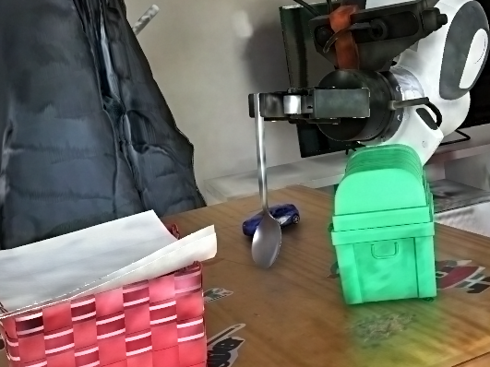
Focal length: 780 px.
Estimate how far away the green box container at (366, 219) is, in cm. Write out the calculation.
Real size ≈ 8.1 cm
Opposite edges: (327, 228), (433, 218)
Size in pixels = √((433 − 327)² + (228 − 218)²) = 106 px
Depth = focal length × real size / size in pixels = 780 × 8.1 / 106 = 59.6 cm
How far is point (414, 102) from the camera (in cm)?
79.4
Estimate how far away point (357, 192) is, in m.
0.583
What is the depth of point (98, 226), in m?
0.550
